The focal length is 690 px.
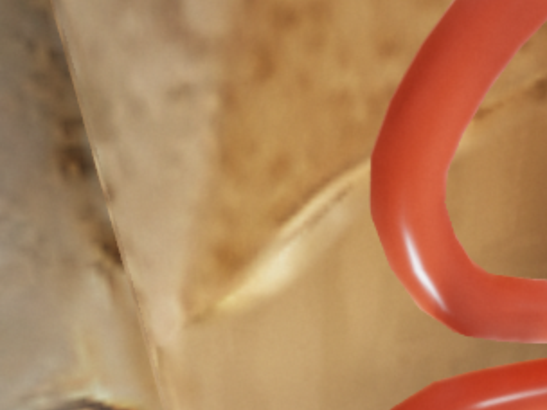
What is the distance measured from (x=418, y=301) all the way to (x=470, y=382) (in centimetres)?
1.5

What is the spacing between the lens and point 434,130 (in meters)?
0.062

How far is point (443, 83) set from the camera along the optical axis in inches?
2.39

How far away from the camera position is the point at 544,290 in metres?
0.074

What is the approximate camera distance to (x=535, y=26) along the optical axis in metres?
0.061

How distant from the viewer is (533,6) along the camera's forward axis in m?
0.060

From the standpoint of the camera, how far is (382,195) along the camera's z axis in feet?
0.213

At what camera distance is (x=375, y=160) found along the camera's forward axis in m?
0.065

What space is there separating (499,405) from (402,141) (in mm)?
35

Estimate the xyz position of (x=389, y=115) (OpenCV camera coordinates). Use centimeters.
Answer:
(1.1, -0.8, 6.4)

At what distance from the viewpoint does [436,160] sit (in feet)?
0.206

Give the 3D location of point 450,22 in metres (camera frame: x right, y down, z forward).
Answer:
(0.016, -0.017, 0.061)

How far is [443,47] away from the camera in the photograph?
0.200 ft

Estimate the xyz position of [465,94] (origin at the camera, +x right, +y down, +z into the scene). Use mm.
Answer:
(17, -10, 61)
